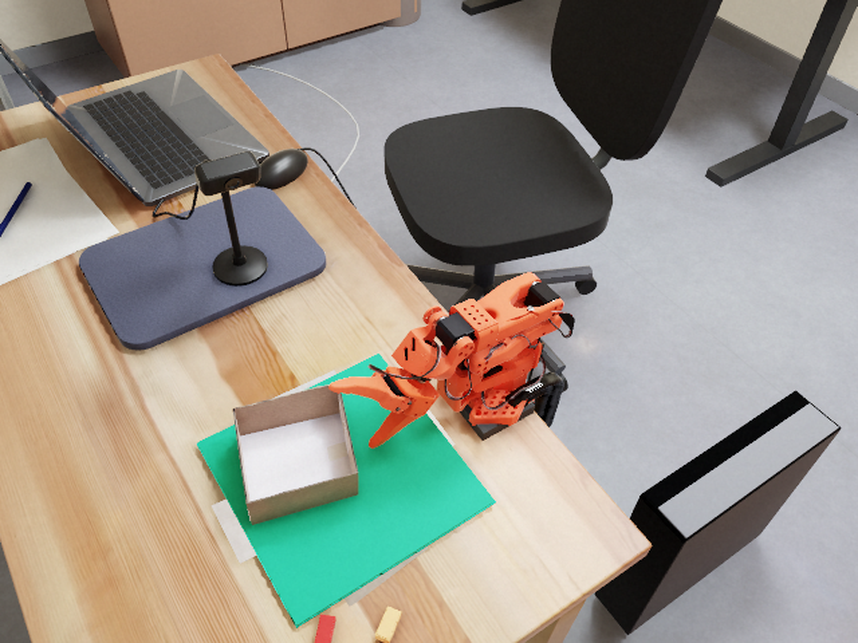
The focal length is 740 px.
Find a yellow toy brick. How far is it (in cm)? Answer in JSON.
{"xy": [384, 635], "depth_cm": 73.3}
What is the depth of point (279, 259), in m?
1.064
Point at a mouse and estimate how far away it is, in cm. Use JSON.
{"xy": [280, 173], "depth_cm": 118.1}
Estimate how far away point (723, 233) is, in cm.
226.4
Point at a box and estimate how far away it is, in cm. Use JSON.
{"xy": [318, 462], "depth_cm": 85.3}
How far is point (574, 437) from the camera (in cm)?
176.2
